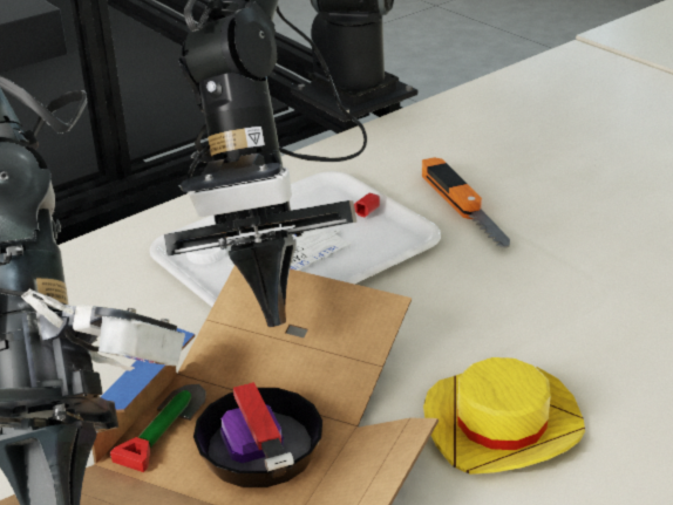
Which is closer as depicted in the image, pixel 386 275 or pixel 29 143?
pixel 29 143

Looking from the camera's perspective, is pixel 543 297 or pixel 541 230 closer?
pixel 543 297

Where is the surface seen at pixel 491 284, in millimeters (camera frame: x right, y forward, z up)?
(154, 1070, -31)

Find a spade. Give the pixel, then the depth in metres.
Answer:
[170, 409], 0.901 metres

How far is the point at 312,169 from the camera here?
1.279m

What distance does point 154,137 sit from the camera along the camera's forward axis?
4.535ft

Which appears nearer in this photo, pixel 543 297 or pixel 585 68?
pixel 543 297

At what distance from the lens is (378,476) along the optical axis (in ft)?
2.646

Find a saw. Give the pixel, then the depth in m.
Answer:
(463, 195), 1.178 m

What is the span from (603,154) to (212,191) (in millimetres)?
624

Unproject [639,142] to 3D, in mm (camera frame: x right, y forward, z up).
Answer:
(369, 1316, 134)

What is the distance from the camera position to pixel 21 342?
0.681 m

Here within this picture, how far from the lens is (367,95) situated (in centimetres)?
137.6

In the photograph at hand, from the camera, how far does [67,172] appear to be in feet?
4.294

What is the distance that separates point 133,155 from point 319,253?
1.147 feet

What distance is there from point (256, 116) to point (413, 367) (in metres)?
0.262

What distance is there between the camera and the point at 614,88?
1.448 m

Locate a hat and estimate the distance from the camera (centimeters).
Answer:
[477, 401], 85.9 centimeters

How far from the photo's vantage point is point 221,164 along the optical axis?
87.0 cm

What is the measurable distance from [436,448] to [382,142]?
543 mm

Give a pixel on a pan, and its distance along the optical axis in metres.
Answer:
(209, 439), 0.883 metres
